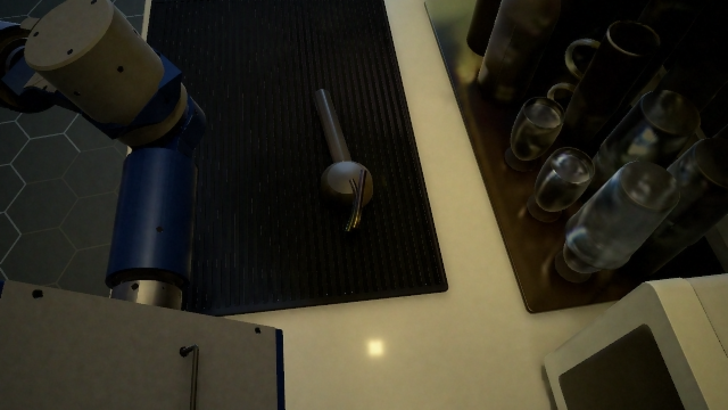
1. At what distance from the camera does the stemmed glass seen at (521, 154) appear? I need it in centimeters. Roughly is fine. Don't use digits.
Seventy centimetres
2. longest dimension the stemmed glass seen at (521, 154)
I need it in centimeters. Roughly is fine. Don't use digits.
Eleven centimetres
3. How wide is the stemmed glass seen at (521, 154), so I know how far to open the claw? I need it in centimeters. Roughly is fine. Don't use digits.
Six centimetres
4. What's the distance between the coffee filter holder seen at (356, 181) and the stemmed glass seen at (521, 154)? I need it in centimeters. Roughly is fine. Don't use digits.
Twenty-three centimetres
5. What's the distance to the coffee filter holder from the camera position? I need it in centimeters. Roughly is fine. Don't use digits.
Sixty-seven centimetres
